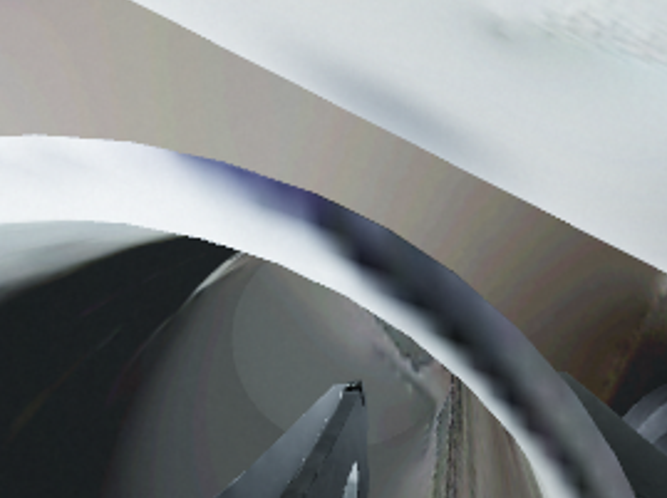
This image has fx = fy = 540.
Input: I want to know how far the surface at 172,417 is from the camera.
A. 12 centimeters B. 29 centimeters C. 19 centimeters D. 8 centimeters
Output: C
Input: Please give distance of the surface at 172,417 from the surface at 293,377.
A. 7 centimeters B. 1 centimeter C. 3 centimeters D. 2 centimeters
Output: A
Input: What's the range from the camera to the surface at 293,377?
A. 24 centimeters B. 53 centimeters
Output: A
